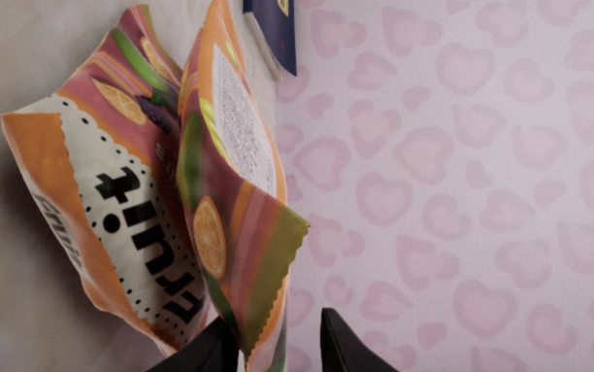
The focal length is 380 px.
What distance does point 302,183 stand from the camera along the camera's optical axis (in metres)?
0.512

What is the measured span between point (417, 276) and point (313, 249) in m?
0.135

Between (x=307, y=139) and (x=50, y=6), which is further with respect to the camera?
(x=307, y=139)

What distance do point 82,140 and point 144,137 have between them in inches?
0.86

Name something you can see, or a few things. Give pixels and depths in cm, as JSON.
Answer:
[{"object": "dark blue thin book", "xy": [278, 23], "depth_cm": 45.9}]

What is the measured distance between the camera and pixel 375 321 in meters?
0.486

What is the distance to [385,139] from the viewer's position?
1.629 ft

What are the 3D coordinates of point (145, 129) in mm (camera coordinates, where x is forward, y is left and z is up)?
(135, 54, 20)

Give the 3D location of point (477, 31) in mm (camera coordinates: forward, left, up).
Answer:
(486, -229, 196)

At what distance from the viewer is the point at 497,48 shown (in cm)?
48.2

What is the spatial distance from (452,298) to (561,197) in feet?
0.582

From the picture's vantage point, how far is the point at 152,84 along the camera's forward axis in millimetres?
161

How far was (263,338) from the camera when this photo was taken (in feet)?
0.404

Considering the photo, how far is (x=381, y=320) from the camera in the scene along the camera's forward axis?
0.484 m

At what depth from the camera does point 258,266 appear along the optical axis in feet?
0.297

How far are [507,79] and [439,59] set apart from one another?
0.086 m

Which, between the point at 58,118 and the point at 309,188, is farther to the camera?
the point at 309,188
